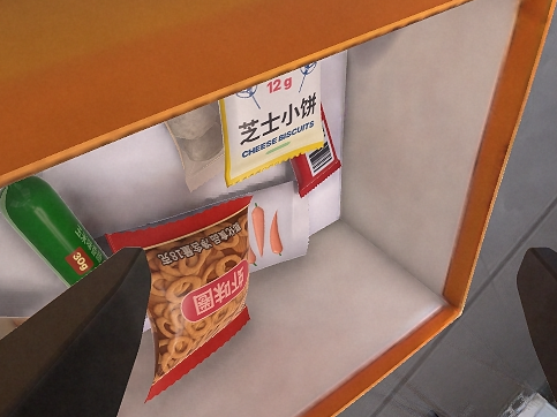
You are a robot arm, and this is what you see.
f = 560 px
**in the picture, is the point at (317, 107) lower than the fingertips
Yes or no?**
No.

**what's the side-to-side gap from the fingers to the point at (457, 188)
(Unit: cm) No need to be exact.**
Taken left-right from the claw, the point at (457, 188) is located 7 centimetres to the right.

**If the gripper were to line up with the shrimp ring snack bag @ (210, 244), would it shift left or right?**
Horizontally, the shrimp ring snack bag @ (210, 244) is offset from the gripper to the left.

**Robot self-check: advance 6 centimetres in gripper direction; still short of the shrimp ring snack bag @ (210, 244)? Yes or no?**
Yes.

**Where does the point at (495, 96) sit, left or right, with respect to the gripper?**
Measured against the claw, the point at (495, 96) lies right.

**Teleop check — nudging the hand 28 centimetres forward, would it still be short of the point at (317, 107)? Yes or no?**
No.

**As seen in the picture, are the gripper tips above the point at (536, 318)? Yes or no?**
Yes.

